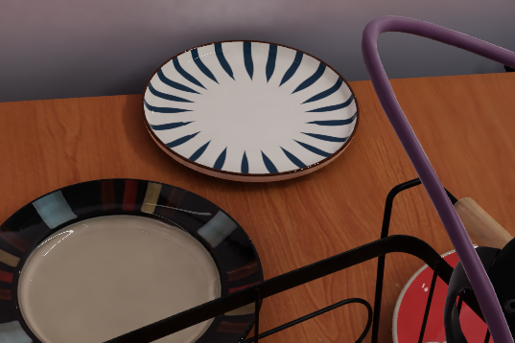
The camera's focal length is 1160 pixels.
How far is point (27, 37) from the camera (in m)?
1.15
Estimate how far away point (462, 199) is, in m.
0.72
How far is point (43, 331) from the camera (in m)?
0.88
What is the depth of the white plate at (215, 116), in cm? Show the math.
Physical size ≈ 20.3 cm
Edges: (142, 111), (359, 111)
Size in pixels = 359 - 142 = 217 px
Depth = focal length × physical size / size in pixels = 1160 × 20.3 / 217 = 108.5 cm
